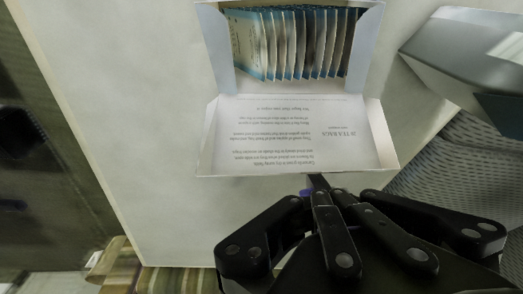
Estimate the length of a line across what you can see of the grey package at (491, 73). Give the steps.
Actual size ≈ 9.3 cm
Endpoints: (486, 122), (499, 11)
Size in pixels = √((499 - 486)² + (122 - 11)²) = 112 px
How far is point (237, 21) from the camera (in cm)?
17.5
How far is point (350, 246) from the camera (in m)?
0.07
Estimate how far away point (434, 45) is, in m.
0.18
